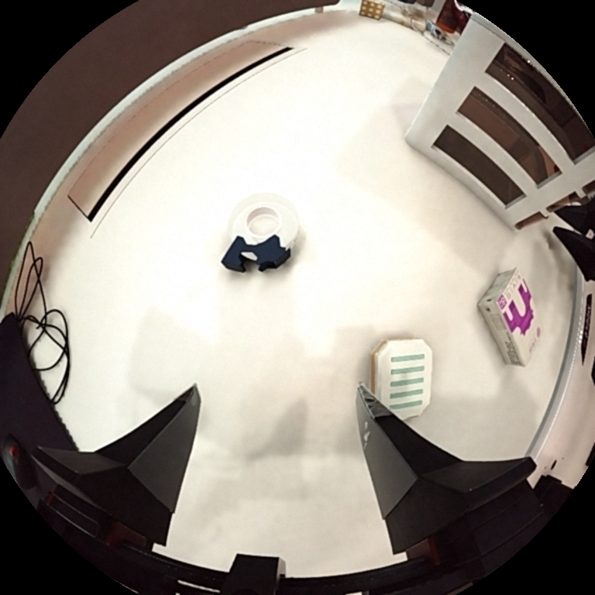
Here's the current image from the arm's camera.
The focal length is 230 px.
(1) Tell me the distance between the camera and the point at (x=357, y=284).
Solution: Somewhere near 6.3in.
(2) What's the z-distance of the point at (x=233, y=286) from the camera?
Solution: I'd estimate 6.2in.
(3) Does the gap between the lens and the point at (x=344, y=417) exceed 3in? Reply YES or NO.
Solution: YES
